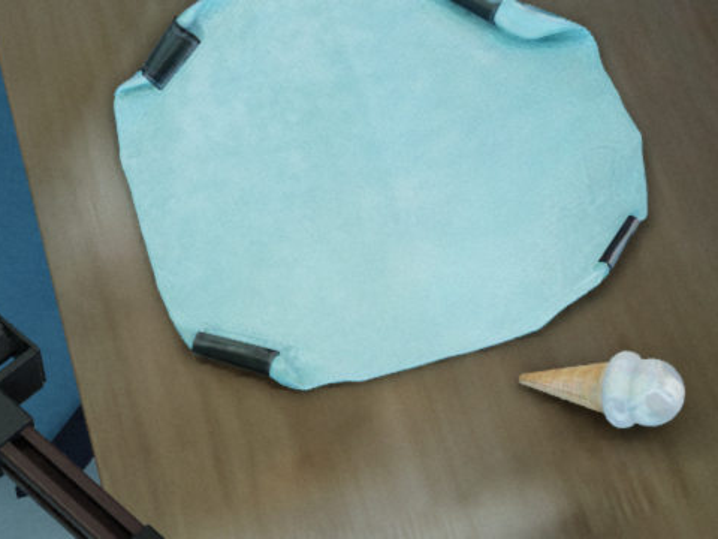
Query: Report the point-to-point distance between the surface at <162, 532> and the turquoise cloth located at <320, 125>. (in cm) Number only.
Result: 30
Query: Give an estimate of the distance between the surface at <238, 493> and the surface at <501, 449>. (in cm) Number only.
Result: 15
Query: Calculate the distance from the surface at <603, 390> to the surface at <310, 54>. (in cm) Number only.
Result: 32
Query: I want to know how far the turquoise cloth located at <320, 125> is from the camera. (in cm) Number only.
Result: 148
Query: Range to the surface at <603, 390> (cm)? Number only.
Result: 133
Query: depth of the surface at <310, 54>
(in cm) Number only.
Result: 151
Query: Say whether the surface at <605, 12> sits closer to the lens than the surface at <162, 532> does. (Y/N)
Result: N
